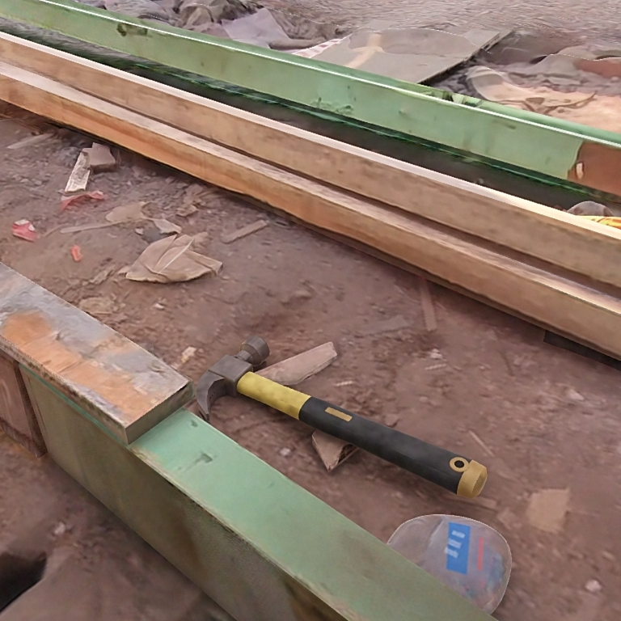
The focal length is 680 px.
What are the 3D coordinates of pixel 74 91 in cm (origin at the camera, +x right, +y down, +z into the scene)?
(-35.0, -32.5, 100.5)

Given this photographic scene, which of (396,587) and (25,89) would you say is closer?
(396,587)

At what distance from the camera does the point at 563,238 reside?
1.993ft

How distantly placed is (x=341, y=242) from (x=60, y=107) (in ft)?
1.730

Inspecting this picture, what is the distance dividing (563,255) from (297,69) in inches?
20.64

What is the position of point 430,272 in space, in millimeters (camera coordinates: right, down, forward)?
(122, -38, 687)

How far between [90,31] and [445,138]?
75.8 cm

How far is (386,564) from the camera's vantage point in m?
0.383

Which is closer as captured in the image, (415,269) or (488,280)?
(488,280)

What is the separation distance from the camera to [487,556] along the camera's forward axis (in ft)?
1.538

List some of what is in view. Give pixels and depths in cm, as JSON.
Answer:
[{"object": "pale wood chip", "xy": [323, 356], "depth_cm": 66.4}, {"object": "long green beam", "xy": [296, 547], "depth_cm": 39.3}, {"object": "crumpled brown leaf", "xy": [165, 263], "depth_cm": 75.3}, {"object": "long pale wooden planks", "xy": [120, 109], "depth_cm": 94.8}, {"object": "weathered wooden board", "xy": [129, 378], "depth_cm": 48.5}]

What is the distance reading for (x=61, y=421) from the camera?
52.0 centimetres

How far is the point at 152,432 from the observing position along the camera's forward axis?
466 millimetres

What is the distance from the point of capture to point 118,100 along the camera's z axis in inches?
37.65

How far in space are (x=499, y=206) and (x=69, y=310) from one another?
15.60 inches

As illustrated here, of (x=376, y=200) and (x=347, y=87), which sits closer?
(x=376, y=200)

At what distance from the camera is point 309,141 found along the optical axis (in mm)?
763

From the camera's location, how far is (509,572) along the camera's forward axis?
472 mm
